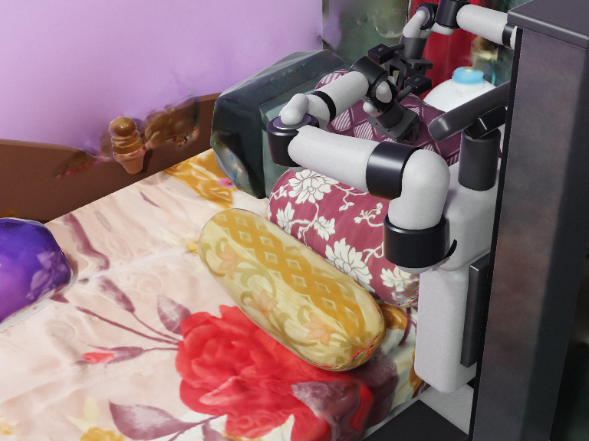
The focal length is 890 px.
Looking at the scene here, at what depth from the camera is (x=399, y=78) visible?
6.465ft

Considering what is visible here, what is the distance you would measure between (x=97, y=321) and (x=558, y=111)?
1.11m

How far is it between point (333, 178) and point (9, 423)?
2.672 ft

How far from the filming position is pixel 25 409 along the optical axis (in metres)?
1.71

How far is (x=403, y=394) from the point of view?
6.199 feet

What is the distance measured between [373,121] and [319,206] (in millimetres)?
235

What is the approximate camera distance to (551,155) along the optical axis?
122.9cm

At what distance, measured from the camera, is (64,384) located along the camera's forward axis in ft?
5.75

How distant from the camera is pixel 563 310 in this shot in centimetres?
141.8

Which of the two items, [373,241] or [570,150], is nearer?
[570,150]

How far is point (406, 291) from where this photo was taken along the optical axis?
183.7cm

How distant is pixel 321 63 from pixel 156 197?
54.9 centimetres

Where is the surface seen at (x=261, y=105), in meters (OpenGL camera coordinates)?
(-0.082, 0.283, -2.175)

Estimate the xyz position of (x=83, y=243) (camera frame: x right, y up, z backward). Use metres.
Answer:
(-0.511, -0.055, -2.140)

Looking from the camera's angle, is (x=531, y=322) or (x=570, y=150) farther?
(x=531, y=322)

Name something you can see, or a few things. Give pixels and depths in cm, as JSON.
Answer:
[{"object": "gold patterned bolster pillow", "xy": [249, 264], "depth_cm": 184.9}, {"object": "purple patterned pillow", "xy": [8, 285], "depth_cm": 185.7}]

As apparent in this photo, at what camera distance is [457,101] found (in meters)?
2.36
